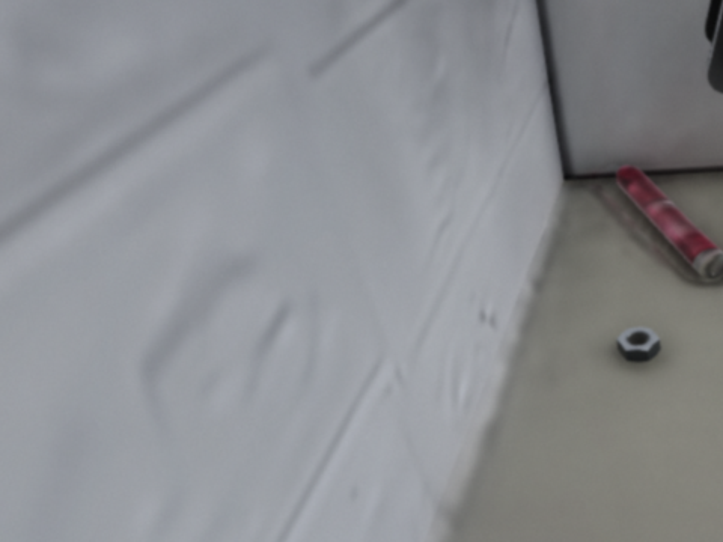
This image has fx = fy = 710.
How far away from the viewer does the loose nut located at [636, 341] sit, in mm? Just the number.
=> 234
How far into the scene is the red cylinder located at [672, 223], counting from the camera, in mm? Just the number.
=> 274
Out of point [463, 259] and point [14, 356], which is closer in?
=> point [14, 356]
